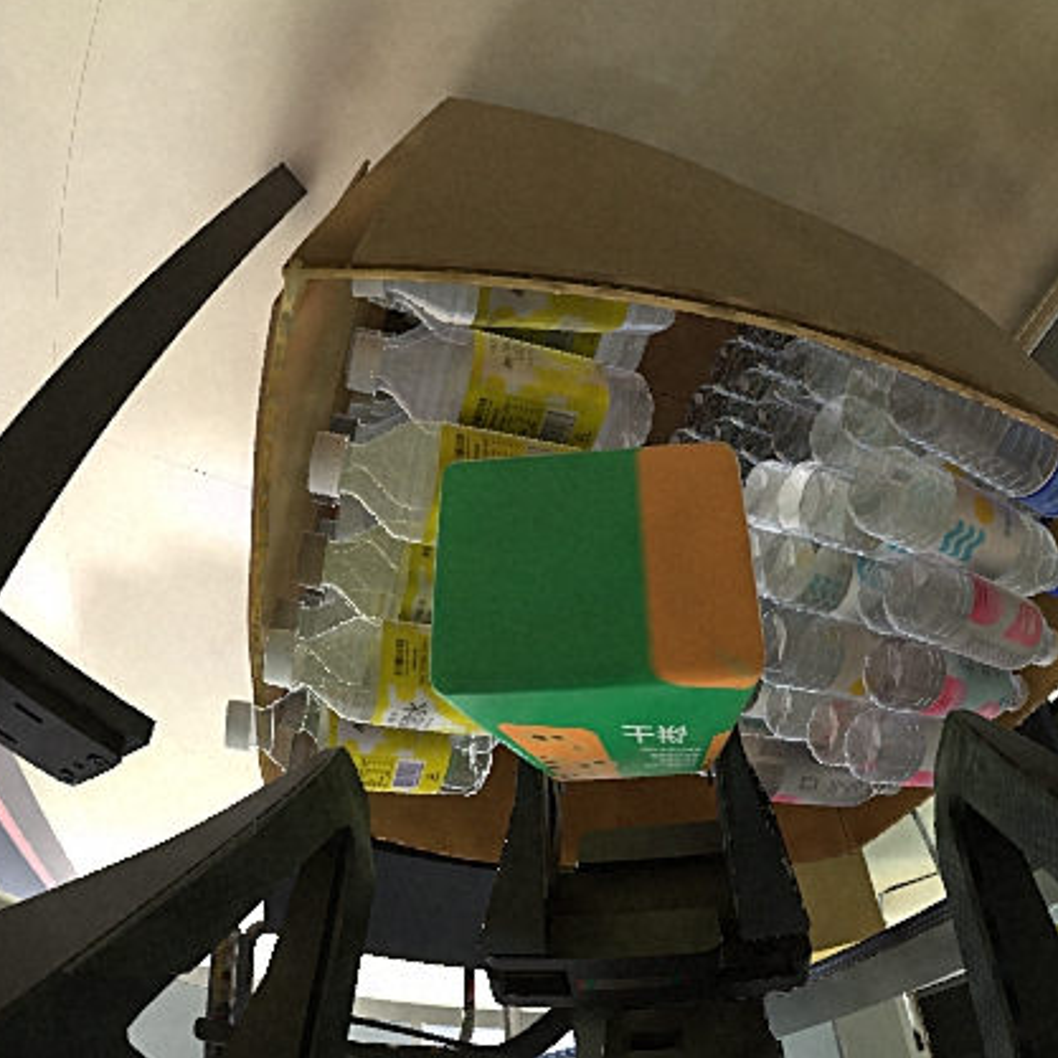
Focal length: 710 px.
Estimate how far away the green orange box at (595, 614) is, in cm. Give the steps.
True size ≈ 5.1 cm
Endpoints: (431, 626), (758, 603)
Apparent size = √((758 - 431)² + (626 - 603)²) = 328 px
Depth = focal length × true size / apparent size = 710 × 5.1 / 328 = 11.0 cm
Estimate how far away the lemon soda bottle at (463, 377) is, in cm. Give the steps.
True size ≈ 16.4 cm
Endpoints: (352, 356), (651, 413)
Apparent size = √((651 - 352)² + (413 - 356)²) = 304 px
Depth = focal length × true size / apparent size = 710 × 16.4 / 304 = 38.3 cm
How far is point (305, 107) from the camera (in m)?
0.564
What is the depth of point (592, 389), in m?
0.382
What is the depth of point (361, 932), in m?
0.082
